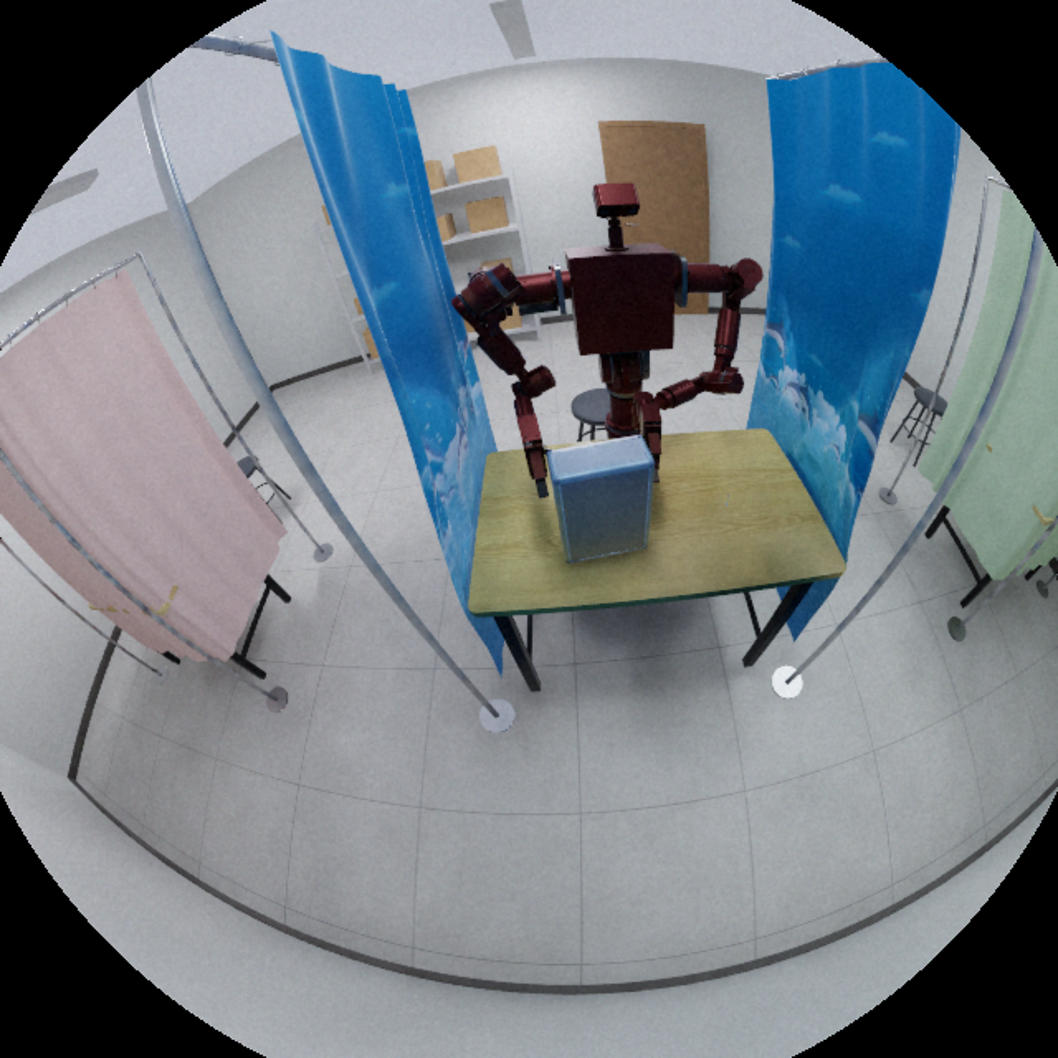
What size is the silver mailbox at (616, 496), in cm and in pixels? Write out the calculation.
Physical size ≈ 21.0 cm
Edge pixels: (555, 507), (652, 490)
Size in pixels = √((652 − 555)² + (507 − 490)²) = 98 px
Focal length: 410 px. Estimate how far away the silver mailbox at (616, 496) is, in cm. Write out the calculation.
Depth = focal length × physical size / size in pixels = 410 × 21.0 / 98 = 87.9 cm
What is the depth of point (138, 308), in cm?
90.5
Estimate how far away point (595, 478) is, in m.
0.794
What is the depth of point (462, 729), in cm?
145.4
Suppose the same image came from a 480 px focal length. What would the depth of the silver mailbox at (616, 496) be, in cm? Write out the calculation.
Depth = focal length × physical size / size in pixels = 480 × 21.0 / 98 = 102.9 cm
